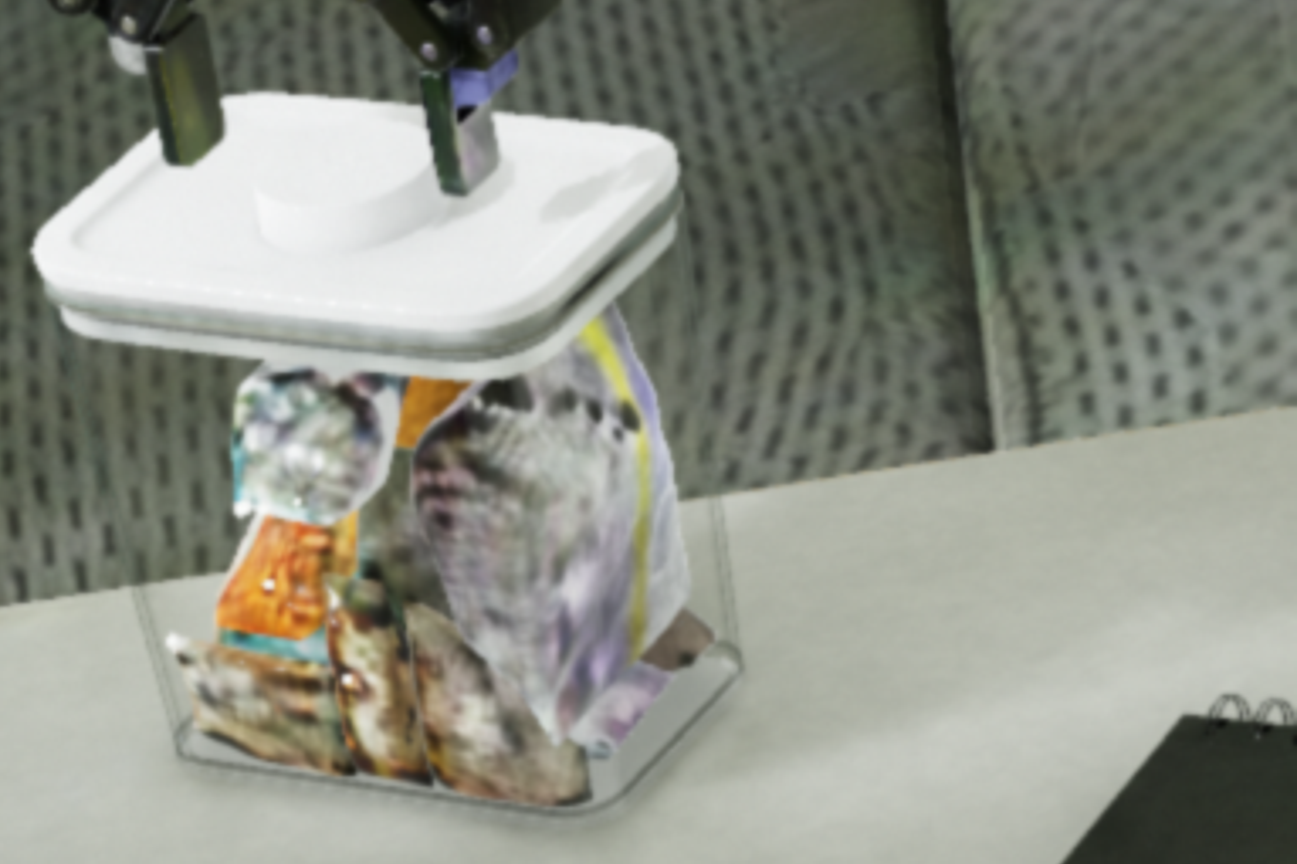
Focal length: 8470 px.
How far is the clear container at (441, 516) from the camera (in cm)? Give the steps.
Physical size: about 16.2 cm
Edge pixels: (132, 587), (721, 496)
Apparent size = sqrt((721 - 132)^2 + (587 - 496)^2) = 596 px
Depth = focal length * physical size / apparent size = 8470 * 16.2 / 596 = 230.2 cm
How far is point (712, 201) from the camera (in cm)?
271.3
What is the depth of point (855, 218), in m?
2.700
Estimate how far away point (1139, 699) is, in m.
2.260
